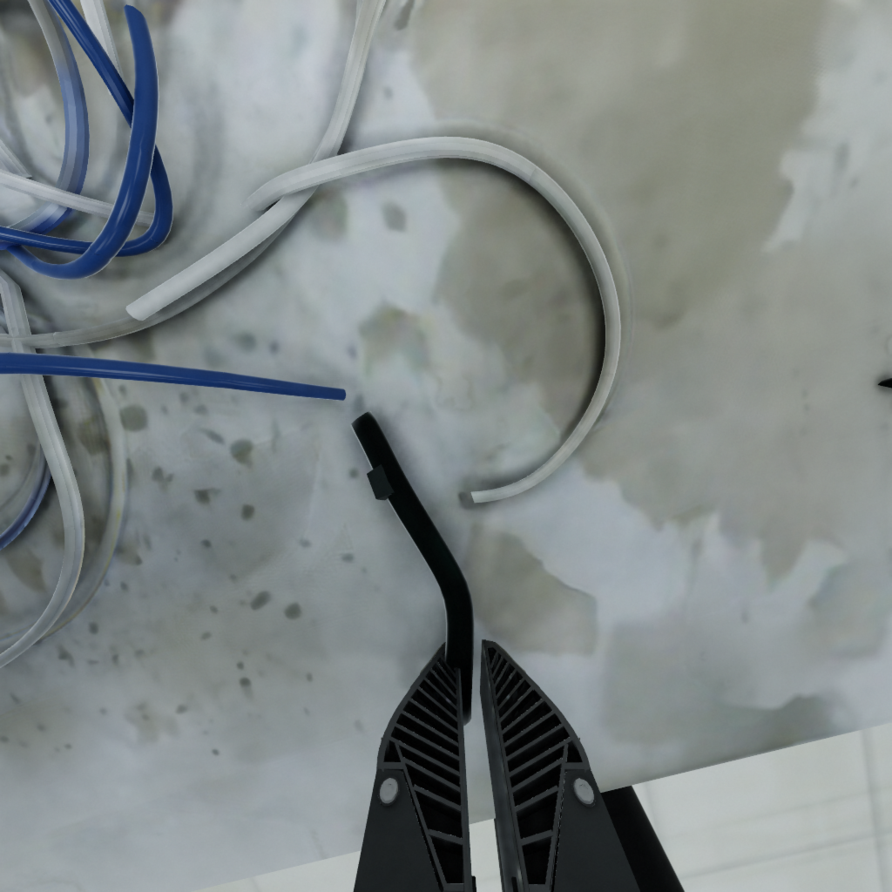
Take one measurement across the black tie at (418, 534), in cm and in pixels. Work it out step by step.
Actual size: about 10.8 cm
Edges: (371, 412), (472, 673)
Size in pixels = sqrt((472 - 371)^2 + (673 - 412)^2) = 280 px
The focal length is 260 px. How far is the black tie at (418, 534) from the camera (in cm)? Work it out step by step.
Distance from the camera = focal length * actual size / size in pixels = 260 * 10.8 / 280 = 10.0 cm
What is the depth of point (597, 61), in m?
0.101
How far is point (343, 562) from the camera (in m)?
0.124
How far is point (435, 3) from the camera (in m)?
0.099
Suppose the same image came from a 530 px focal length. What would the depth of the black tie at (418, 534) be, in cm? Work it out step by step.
Distance from the camera = focal length * actual size / size in pixels = 530 * 10.8 / 280 = 20.4 cm
